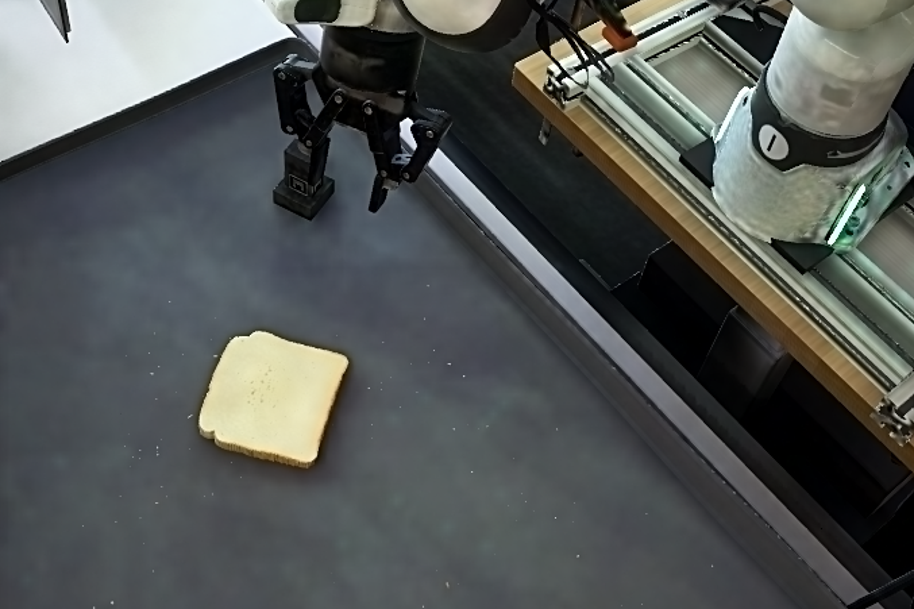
Q: How wide is the bread slice at pixel column 251, row 386 where the fingers would close on it? Answer in a sentence.
A: Side to side, the width of the bread slice at pixel column 251, row 386 is about 4.0 inches.
Q: What's the range from the camera to the bread slice at pixel column 251, row 386? Answer in a sentence.
A: The z-distance from the camera to the bread slice at pixel column 251, row 386 is 37.6 inches.
